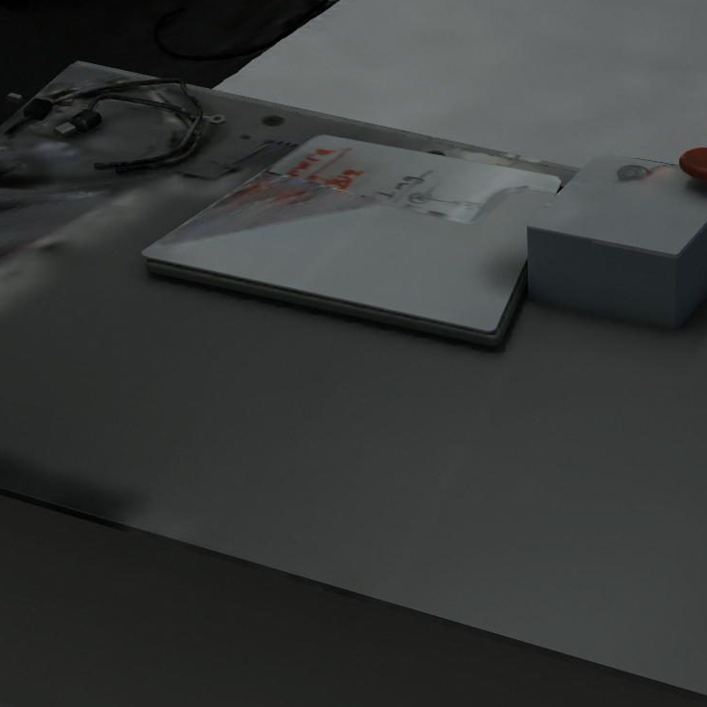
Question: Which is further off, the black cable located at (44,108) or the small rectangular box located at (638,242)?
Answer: black cable

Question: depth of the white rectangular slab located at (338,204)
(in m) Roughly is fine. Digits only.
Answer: 2.0

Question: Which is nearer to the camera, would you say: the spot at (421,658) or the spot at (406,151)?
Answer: spot at (421,658)

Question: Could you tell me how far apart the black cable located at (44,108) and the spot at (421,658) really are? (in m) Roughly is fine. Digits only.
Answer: 0.7

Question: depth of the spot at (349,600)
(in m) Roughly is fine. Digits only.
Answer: 1.7

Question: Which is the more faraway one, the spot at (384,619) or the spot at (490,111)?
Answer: spot at (490,111)

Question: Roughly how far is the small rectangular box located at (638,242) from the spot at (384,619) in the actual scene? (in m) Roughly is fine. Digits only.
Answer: 0.3

